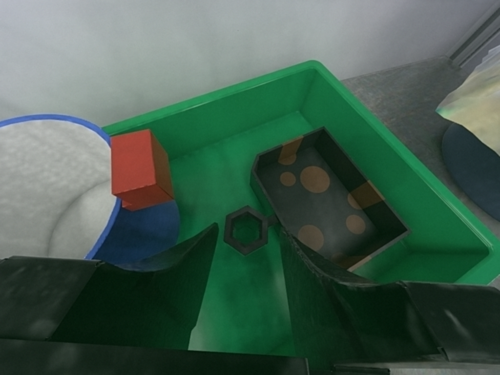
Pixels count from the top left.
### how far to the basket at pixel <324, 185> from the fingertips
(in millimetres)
I'd put it at 109 mm.

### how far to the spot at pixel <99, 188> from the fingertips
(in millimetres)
I'd put it at 143 mm.

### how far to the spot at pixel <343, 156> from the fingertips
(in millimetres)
I'd put it at 123 mm.

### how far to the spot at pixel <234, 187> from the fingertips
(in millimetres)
I'd put it at 67 mm.

